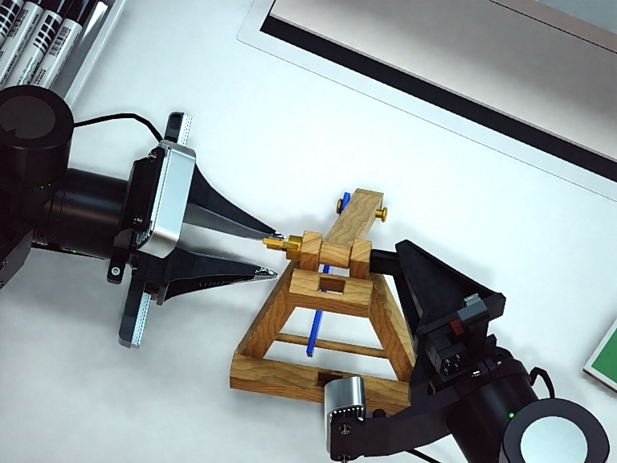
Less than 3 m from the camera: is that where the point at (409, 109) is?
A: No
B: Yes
B: Yes

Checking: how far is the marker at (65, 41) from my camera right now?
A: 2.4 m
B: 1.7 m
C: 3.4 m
B: 1.7 m

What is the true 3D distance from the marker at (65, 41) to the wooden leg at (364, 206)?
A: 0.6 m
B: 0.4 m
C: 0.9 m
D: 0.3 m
D: 0.3 m

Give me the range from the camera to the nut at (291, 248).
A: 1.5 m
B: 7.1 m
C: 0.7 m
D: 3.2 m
A: 1.5 m

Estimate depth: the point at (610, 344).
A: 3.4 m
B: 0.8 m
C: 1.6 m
C: 1.6 m

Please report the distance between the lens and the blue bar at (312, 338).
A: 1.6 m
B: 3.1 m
A: 1.6 m

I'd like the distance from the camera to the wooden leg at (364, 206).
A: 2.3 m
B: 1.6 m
B: 1.6 m

